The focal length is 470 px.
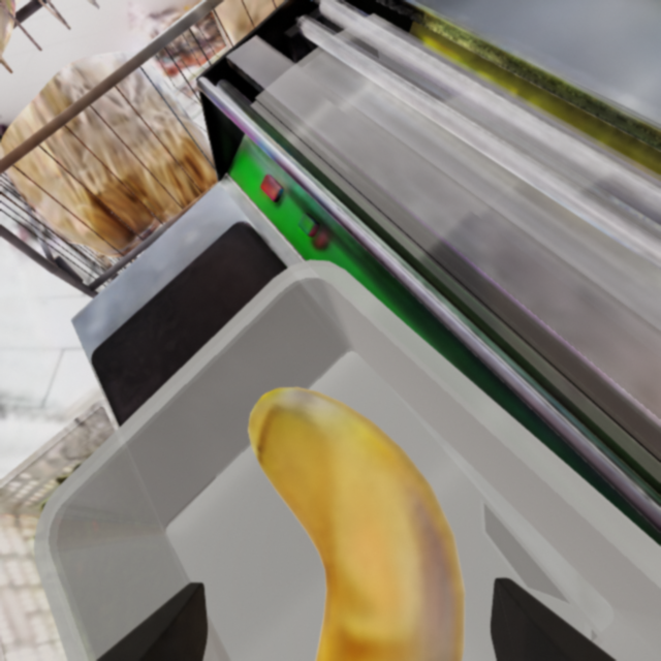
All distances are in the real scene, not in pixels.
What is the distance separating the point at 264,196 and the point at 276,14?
9.8cm

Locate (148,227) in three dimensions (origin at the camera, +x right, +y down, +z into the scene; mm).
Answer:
(-252, -142, 657)

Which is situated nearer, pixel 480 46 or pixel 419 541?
pixel 419 541

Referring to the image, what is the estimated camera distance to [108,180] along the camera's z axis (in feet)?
1.951

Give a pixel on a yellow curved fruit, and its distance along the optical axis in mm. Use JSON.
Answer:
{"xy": [358, 520], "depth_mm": 164}

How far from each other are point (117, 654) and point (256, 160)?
0.887ft

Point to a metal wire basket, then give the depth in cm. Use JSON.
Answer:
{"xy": [184, 24], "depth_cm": 44.2}

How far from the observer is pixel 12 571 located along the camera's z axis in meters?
1.068

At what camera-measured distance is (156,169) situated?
0.579m

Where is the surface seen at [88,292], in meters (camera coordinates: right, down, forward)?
(-0.283, -0.044, 0.555)

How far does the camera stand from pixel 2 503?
112.7 centimetres

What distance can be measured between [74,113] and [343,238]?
33.9 centimetres

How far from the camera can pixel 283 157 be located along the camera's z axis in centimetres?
21.4

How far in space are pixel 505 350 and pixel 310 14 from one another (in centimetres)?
22.7

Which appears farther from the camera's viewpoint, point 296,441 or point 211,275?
point 211,275

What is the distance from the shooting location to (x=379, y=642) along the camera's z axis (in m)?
0.149

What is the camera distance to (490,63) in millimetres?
233

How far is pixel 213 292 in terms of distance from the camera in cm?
27.4

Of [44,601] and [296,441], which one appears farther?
[44,601]
